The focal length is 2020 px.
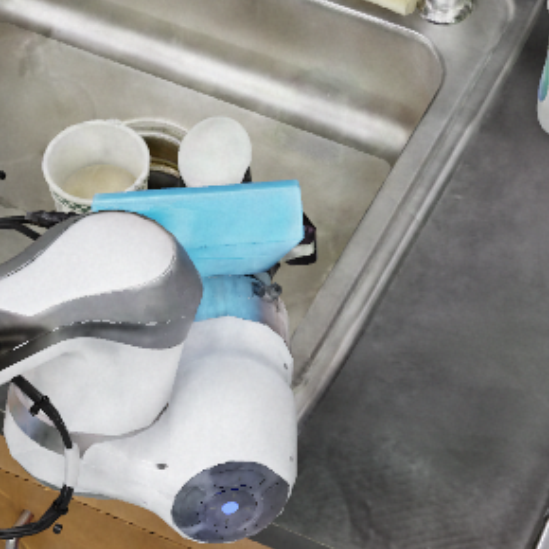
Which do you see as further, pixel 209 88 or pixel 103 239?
pixel 209 88

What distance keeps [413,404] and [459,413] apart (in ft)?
0.11

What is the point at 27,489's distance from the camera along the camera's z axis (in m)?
1.58

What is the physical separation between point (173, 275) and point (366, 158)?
57.9cm

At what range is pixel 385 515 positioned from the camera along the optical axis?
1.37 m

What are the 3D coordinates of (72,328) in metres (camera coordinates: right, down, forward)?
(-0.113, 0.030, 1.135)

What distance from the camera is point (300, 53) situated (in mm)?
1723

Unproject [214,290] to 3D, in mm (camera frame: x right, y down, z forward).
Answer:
(-38, 10, 1301)

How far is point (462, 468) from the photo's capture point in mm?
1393

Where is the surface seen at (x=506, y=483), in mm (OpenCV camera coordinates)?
(160, 144, 1384)

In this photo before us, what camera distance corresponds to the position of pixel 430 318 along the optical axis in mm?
1468

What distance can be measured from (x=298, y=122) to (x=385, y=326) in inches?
13.07

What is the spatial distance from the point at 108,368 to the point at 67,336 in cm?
4.4

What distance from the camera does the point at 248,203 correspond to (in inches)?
50.68

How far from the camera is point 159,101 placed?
1.77 m

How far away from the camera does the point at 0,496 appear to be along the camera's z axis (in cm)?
161.4

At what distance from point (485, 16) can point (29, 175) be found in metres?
0.41

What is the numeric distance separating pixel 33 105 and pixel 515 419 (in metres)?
0.58

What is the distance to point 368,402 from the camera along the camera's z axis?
142.7 centimetres

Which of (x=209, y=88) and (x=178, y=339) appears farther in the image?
(x=209, y=88)
